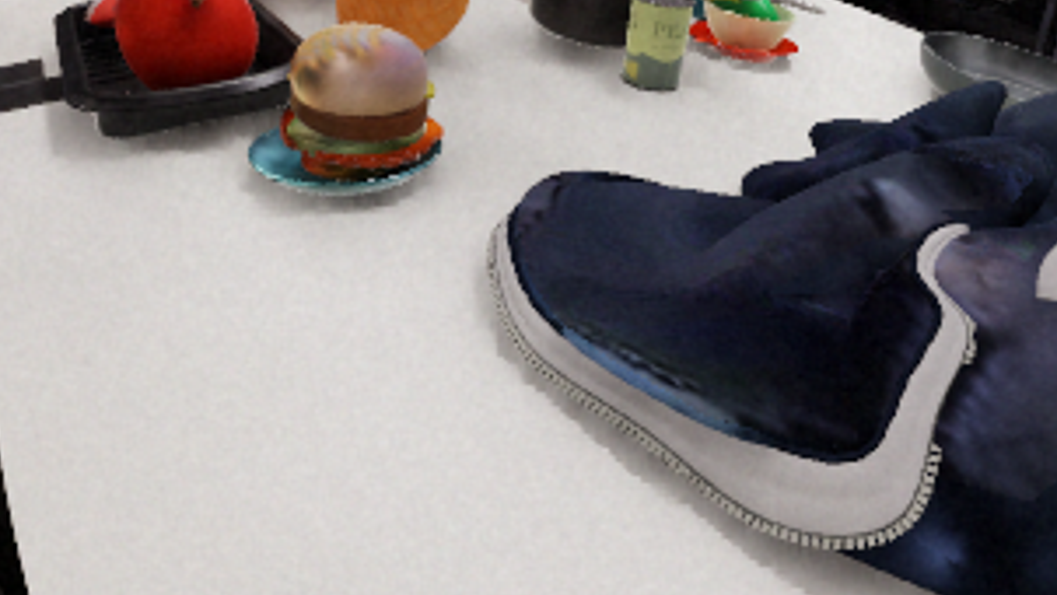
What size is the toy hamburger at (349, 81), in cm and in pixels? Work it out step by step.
Actual size ≈ 7.5 cm
Endpoints: (335, 25), (373, 177)
Size in the image = sqrt((373 - 335)^2 + (177 - 25)^2) = 157 px
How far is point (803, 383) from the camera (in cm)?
22.3
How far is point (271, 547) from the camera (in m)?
0.189
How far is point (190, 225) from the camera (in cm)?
31.7
